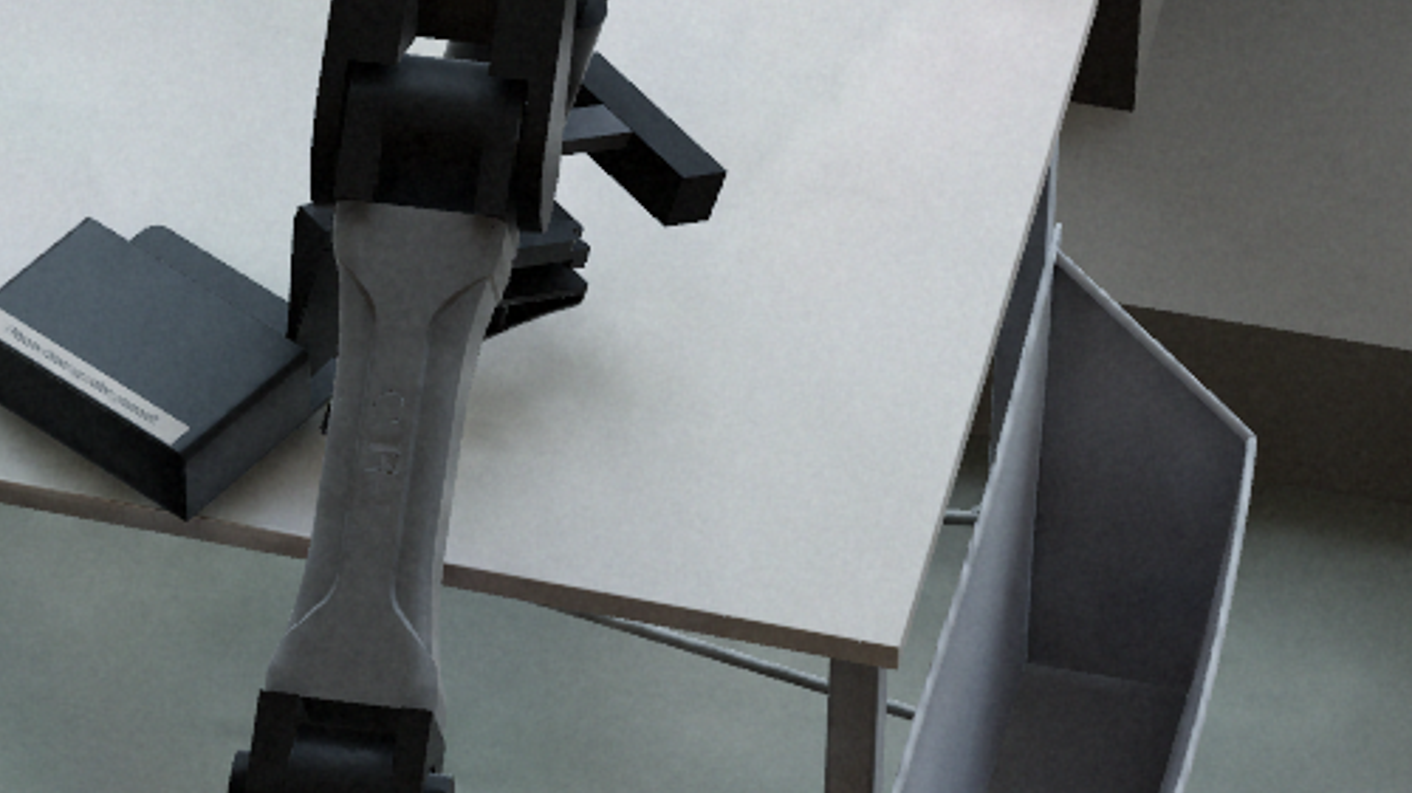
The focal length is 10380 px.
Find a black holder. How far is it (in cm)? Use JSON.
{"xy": [145, 410], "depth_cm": 425.1}
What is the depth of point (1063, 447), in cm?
466.2
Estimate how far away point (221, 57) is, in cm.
445.2
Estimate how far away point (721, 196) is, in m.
4.398
